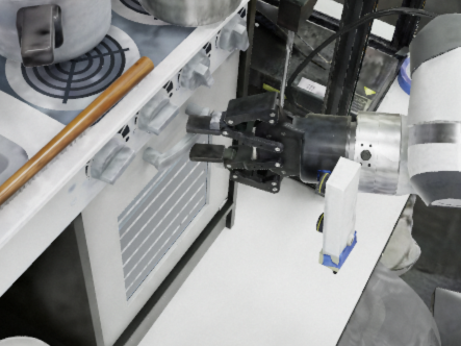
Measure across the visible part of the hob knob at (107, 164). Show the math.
Actual span ≈ 4.1 cm
Edges: (96, 179), (124, 143)
Span in pixels = sqrt((124 - 96)^2 + (179 - 143)^2) = 46 px
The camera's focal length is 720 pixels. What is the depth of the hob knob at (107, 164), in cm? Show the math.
Depth = focal length * actual span / span in pixels = 720 * 4.1 / 46 = 64.2 cm
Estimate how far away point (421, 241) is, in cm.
223.8
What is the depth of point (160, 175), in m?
0.853
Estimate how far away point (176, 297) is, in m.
1.082
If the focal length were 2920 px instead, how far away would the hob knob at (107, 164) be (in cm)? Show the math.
Depth = focal length * actual span / span in pixels = 2920 * 4.1 / 46 = 260.3 cm
